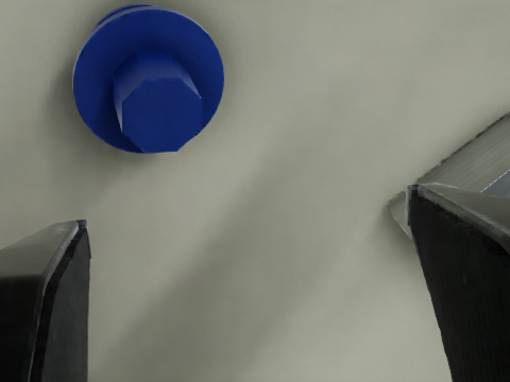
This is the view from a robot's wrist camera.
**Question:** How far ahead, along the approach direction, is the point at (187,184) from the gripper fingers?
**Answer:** ~41 millimetres

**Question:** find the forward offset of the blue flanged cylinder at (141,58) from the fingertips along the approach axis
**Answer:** ~21 millimetres

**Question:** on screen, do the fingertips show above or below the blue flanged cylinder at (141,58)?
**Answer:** Below

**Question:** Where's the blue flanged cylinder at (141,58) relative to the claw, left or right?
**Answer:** Left

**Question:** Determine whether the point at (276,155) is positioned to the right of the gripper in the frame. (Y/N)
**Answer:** Y

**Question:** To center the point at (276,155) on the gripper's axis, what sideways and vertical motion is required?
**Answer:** Right 12 millimetres, down 14 millimetres

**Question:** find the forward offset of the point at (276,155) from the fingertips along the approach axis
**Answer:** ~43 millimetres

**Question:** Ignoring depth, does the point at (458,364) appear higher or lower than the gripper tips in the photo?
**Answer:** Lower

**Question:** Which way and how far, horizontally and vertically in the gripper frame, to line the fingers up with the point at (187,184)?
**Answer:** Left 4 millimetres, down 18 millimetres

